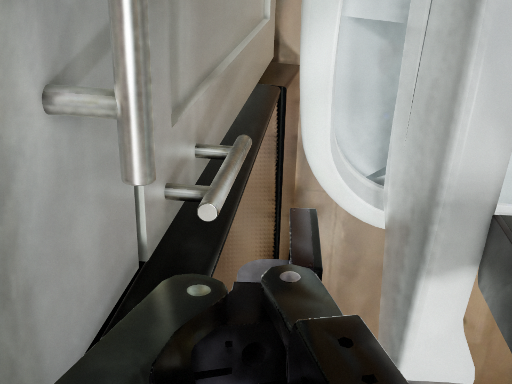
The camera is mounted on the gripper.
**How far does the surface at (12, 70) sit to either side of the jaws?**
That's 0.110 m left.

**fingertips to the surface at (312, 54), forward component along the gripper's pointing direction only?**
Still 0.254 m.

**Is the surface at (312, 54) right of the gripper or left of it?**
Left, as far as I can tell.

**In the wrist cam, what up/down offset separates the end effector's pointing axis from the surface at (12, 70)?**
Target offset 0.041 m up.

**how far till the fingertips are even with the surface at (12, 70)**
0.025 m from the fingertips.

